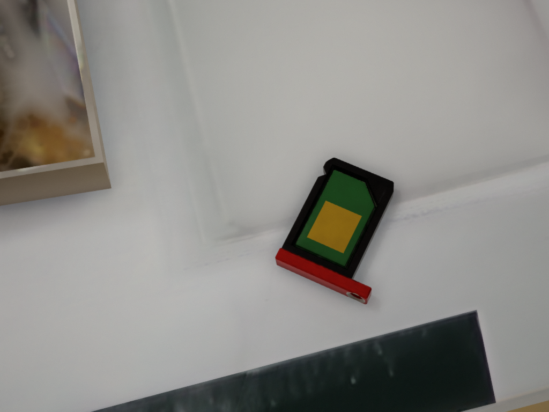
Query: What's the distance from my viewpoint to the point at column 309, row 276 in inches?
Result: 10.0
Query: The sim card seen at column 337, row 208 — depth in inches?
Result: 10.3
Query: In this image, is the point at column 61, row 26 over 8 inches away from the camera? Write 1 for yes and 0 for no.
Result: 1
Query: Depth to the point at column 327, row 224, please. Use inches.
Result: 10.2
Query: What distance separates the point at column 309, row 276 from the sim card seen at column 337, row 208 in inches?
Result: 0.8
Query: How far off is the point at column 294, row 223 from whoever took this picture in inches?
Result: 10.2
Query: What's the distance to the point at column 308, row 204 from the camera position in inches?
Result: 10.3
